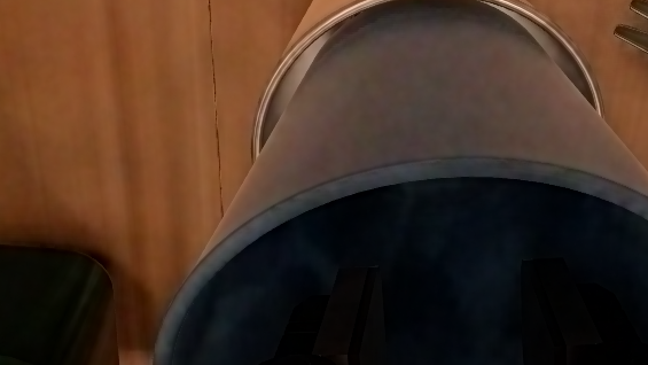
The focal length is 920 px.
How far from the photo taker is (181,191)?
258mm

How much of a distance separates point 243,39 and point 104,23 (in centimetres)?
3.4

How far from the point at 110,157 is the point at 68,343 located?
53 mm

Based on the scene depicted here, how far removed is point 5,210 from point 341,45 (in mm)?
141

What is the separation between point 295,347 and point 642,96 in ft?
0.455

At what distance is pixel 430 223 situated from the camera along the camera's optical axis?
19.8 centimetres

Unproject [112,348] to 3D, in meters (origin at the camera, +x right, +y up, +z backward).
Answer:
(-0.060, -0.047, -0.265)

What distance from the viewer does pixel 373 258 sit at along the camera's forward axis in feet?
0.624

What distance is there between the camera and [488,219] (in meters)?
0.194

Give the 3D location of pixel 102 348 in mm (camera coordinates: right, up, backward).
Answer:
(-60, -45, -252)

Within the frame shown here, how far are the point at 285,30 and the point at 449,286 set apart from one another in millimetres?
83

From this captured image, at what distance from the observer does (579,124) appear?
0.121 meters

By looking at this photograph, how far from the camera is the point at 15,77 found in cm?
24.5

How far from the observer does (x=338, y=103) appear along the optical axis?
5.15 inches

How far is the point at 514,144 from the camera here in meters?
0.107

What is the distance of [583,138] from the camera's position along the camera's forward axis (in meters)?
0.116

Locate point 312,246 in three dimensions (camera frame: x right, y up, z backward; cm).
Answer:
(-0.2, -1.3, -18.1)

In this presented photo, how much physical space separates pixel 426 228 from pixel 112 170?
0.099 metres

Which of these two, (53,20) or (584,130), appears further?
(53,20)
